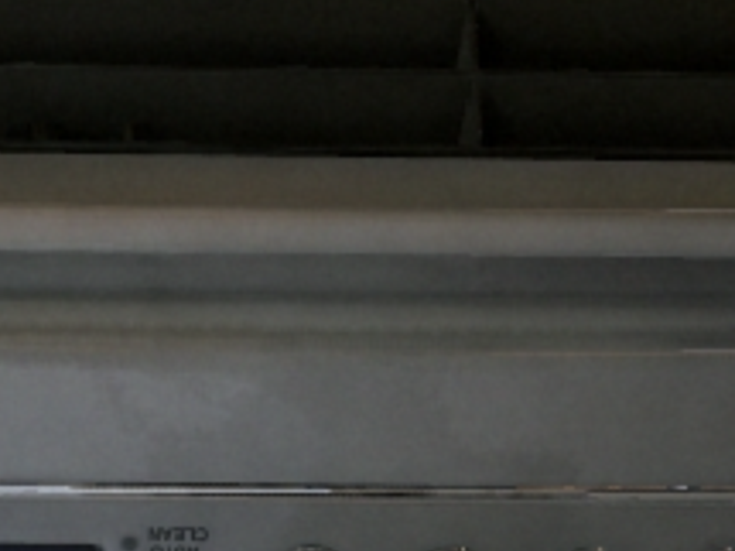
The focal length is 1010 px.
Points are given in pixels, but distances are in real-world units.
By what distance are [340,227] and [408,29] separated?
0.085 m

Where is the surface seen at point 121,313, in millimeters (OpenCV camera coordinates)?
(-47, 7, 188)

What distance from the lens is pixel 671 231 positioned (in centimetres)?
19.6

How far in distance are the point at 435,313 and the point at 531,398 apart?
0.025 metres

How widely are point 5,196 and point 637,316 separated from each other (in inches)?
4.83

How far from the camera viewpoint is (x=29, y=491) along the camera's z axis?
176 millimetres

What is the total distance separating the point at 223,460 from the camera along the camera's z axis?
0.180 meters

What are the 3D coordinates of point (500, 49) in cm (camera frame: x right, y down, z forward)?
(3.3, -5.7, 26.2)

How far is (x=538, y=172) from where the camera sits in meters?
0.210

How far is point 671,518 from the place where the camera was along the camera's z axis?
187 millimetres

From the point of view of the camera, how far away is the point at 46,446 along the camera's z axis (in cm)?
17.7

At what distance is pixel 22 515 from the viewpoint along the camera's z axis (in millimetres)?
176

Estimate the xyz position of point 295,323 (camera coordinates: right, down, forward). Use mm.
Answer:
(-14, 9, 189)

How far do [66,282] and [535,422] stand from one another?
3.69 inches

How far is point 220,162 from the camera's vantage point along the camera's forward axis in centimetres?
20.7

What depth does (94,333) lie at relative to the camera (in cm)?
18.1
